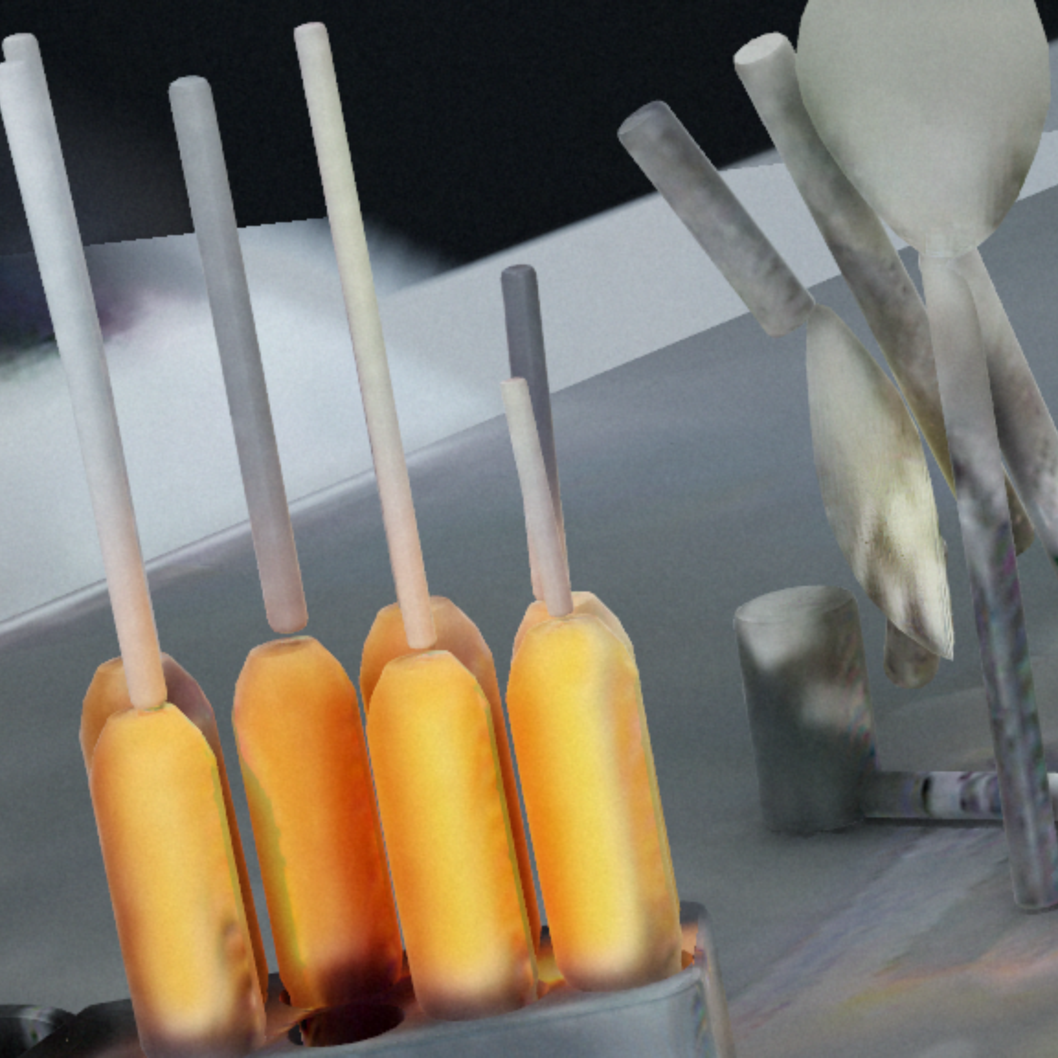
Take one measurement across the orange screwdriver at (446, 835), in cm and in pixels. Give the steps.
Physical size ≈ 1.2 cm
Endpoints: (385, 847), (510, 824)
Size in pixels = √((510 - 385)² + (847 - 824)²) = 127 px
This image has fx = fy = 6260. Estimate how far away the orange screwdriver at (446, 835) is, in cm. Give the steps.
Distance = focal length × physical size / size in pixels = 6260 × 1.2 / 127 = 59.1 cm
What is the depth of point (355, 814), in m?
0.61
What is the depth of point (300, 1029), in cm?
61.1
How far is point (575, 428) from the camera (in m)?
1.04
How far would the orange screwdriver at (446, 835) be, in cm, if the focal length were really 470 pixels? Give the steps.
Distance = focal length × physical size / size in pixels = 470 × 1.2 / 127 = 4.4 cm
